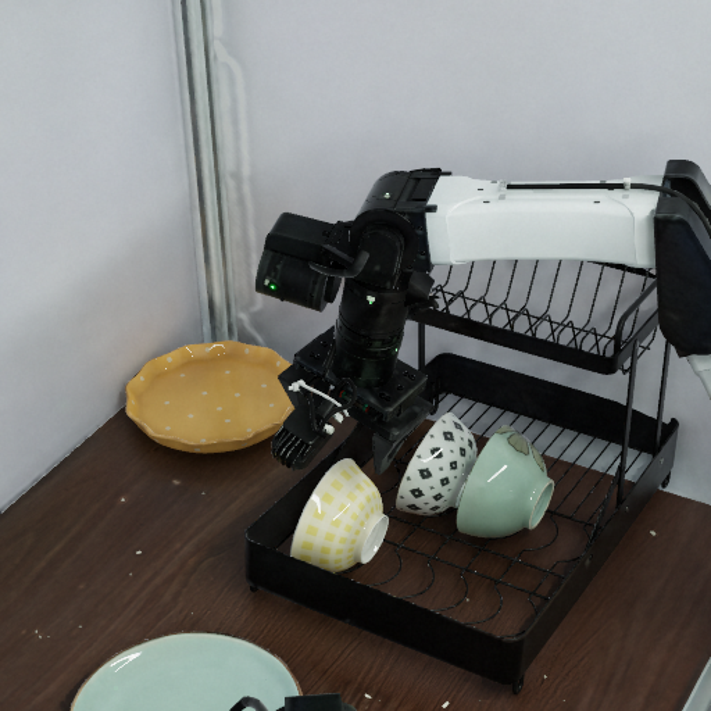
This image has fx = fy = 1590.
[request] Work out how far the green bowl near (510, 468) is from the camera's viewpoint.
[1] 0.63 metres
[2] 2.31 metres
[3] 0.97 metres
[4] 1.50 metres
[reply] [4]
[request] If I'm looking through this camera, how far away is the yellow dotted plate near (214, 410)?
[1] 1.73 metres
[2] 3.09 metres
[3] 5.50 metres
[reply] [1]
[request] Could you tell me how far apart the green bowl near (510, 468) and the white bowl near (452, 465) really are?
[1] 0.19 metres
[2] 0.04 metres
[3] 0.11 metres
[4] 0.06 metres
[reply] [4]
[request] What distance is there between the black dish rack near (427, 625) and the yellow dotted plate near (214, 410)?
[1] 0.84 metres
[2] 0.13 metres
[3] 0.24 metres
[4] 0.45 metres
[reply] [4]
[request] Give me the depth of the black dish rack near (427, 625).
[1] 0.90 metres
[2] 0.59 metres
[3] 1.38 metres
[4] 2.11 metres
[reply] [3]
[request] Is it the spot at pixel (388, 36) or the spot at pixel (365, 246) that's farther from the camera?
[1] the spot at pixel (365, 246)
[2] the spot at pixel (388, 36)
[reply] [2]
